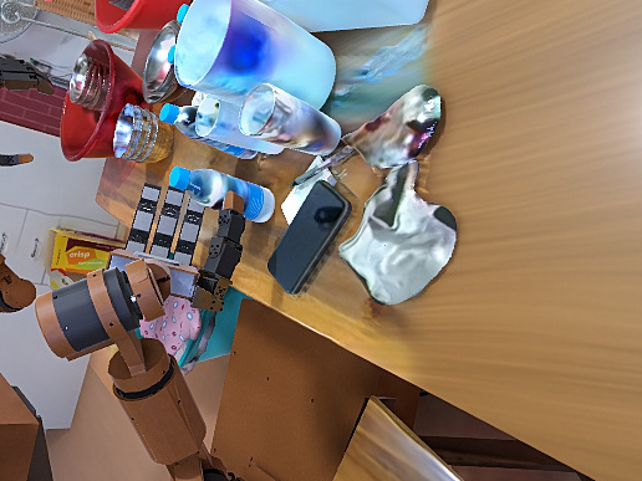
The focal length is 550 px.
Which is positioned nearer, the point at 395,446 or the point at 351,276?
the point at 351,276

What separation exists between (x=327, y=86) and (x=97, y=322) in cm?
49.7

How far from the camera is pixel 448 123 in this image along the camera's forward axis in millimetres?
672

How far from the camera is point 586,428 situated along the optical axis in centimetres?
49.9

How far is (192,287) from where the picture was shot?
0.724 m

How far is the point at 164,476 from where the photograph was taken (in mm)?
2392

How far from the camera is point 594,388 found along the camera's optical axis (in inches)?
19.71

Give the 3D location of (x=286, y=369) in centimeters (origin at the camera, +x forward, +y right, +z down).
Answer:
(144.7, -9.0, 33.9)

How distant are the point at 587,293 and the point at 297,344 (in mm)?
988

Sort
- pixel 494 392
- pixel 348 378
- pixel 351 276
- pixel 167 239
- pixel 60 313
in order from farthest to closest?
pixel 348 378
pixel 167 239
pixel 351 276
pixel 494 392
pixel 60 313

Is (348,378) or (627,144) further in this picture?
(348,378)

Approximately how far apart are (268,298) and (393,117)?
345 mm

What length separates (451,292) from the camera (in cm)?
62.7

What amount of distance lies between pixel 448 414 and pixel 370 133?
0.955m

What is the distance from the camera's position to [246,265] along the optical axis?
929 mm

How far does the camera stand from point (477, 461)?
109.9 centimetres

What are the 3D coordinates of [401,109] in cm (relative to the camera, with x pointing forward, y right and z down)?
(69.9, 10.0, -16.4)
